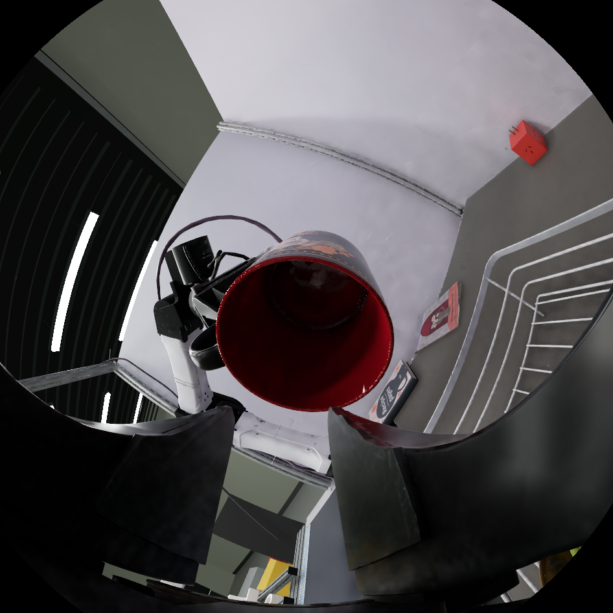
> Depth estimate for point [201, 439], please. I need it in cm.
Around 6.8 cm.
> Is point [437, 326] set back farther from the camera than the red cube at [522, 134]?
Yes.
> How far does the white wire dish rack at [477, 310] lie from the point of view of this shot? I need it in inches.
Around 10.4 in.
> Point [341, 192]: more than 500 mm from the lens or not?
Yes.
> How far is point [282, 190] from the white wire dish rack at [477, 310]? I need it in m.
Around 0.707 m.
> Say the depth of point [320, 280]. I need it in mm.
Around 233 mm.
